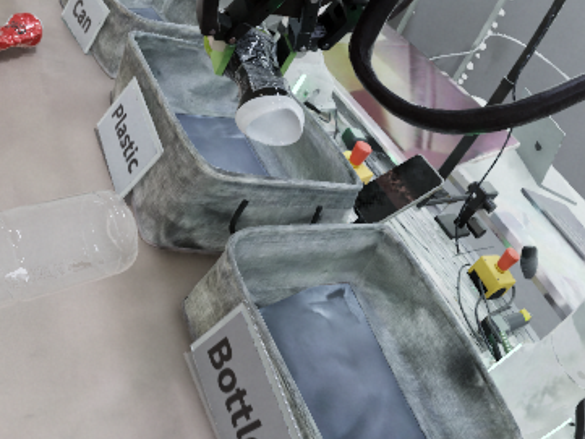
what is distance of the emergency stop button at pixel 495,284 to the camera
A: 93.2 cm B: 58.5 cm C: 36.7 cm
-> A
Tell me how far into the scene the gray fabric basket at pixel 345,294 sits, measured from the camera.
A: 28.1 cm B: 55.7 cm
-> B
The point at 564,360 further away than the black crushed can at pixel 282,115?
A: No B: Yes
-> B
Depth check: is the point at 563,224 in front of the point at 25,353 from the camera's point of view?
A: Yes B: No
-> B
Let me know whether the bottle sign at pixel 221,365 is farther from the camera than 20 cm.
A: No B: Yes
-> B
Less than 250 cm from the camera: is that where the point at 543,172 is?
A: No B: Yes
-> B
